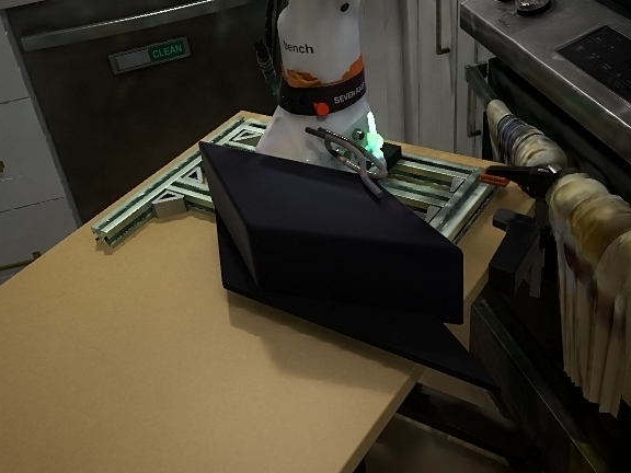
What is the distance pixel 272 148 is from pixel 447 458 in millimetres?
882

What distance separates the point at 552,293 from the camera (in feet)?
4.29

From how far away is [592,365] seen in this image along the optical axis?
1.04 m

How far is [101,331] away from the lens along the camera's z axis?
3.165ft

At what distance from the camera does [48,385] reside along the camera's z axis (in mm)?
895

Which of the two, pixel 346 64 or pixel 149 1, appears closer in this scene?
pixel 346 64

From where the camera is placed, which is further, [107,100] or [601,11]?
[107,100]

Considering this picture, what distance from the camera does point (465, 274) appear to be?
973mm

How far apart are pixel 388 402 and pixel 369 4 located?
1.21 metres

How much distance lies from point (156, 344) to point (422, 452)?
34.54 inches

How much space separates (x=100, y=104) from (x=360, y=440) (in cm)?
122.8

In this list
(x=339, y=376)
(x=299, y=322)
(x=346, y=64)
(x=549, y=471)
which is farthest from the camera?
(x=549, y=471)

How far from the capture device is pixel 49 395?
2.892 feet

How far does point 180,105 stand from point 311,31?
2.904ft

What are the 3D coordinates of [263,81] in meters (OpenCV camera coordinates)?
(-0.127, -0.377, 1.827)

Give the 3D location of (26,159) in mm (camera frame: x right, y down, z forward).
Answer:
(-685, -183, 1761)

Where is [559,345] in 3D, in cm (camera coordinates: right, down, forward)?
(42.5, 19.0, 133.5)

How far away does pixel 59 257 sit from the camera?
1110 millimetres

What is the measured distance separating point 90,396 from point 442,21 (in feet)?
3.71

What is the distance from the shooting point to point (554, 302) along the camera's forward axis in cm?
130.9

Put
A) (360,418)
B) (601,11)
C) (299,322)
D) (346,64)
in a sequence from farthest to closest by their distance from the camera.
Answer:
(601,11) → (346,64) → (299,322) → (360,418)

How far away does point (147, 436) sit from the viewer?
815 millimetres

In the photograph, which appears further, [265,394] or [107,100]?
[107,100]
